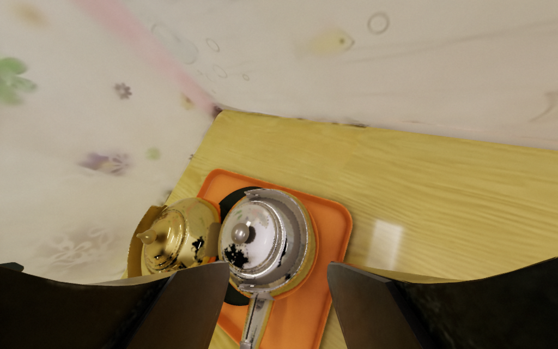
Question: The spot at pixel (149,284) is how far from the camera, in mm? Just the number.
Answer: 44

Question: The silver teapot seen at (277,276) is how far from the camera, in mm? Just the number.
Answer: 173

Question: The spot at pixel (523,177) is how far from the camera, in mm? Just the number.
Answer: 188

